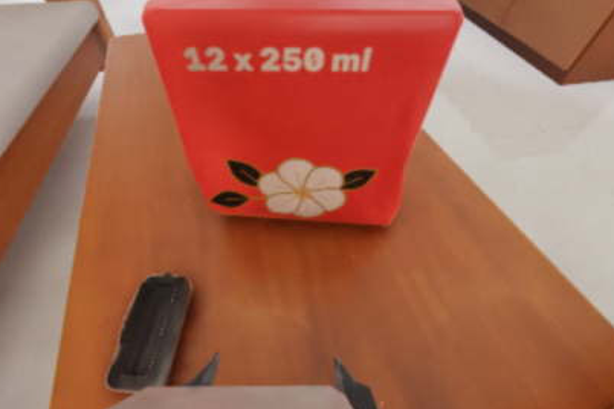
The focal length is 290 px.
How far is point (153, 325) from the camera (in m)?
0.290
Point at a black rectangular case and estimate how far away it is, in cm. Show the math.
Pixel: (148, 316)
Opposite edges: (122, 324), (178, 341)
Apparent size = sqrt((178 - 122)^2 + (341 - 324)^2) = 59 px
Physical size: about 5.7 cm
Depth = focal length * physical size / apparent size = 290 * 5.7 / 59 = 28.0 cm
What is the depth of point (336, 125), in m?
0.260
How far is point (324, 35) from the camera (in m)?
0.203
